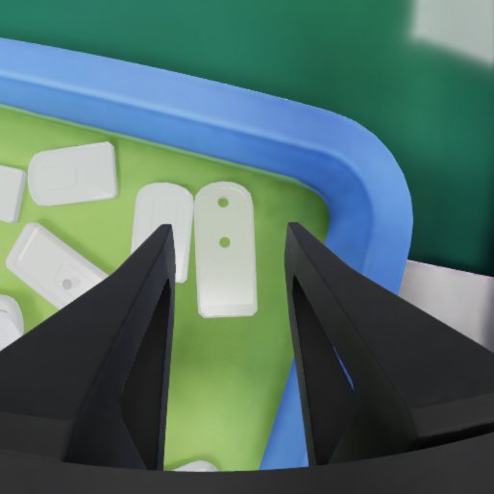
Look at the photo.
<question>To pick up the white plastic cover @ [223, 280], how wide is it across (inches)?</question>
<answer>0.8 inches.</answer>
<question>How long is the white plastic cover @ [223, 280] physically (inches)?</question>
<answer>1.9 inches.</answer>
